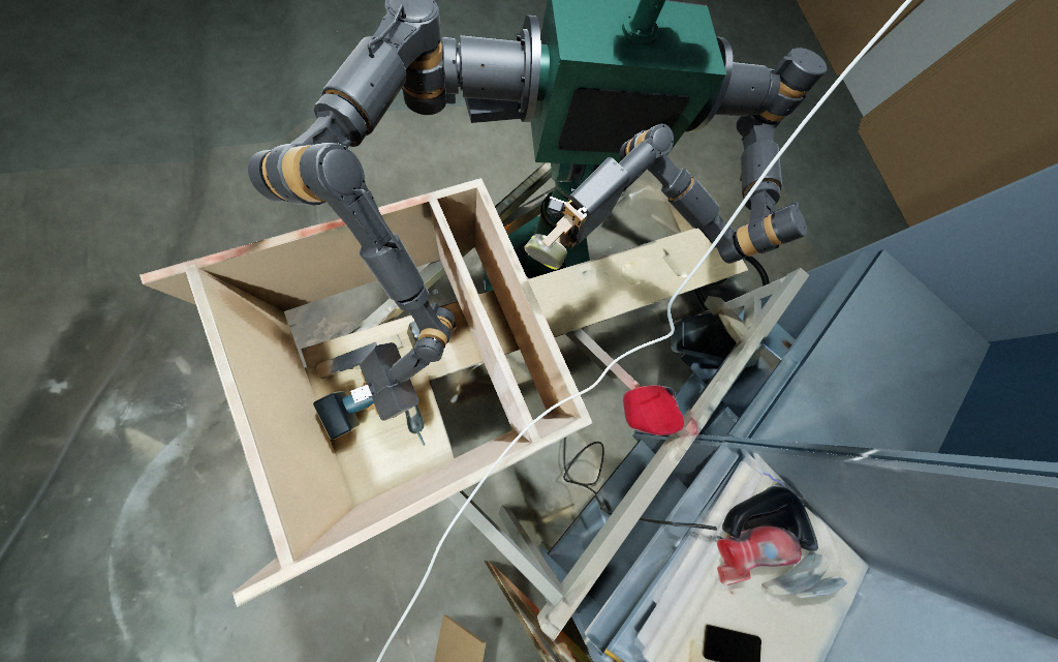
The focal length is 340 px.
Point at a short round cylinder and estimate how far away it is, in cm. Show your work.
Location: (534, 248)
Edge pixels: (528, 242), (563, 259)
Size in the image = √((563 - 528)² + (259 - 242)²) = 39 px
Actual size ≈ 6.5 cm
Depth = focal length × actual size / size in the image = 340 × 6.5 / 39 = 56.7 cm
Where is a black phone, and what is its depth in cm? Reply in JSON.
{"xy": [721, 647], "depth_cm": 79.7}
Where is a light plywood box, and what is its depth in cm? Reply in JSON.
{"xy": [240, 318], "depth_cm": 63.9}
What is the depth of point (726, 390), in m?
1.02
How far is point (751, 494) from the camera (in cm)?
93.6
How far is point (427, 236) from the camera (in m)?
0.80
